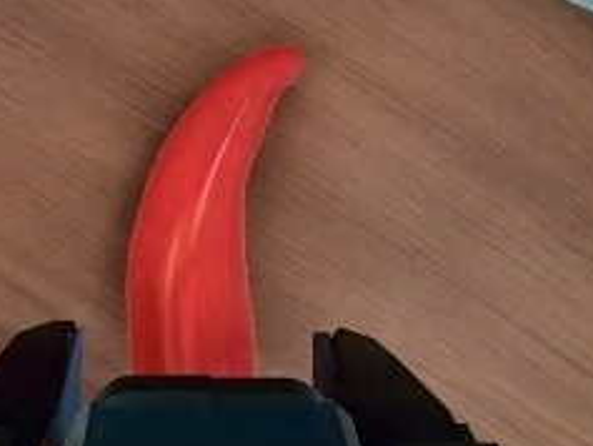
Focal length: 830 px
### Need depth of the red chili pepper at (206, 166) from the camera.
16.5 cm

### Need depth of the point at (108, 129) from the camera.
17.9 cm

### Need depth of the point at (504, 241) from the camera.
20.1 cm

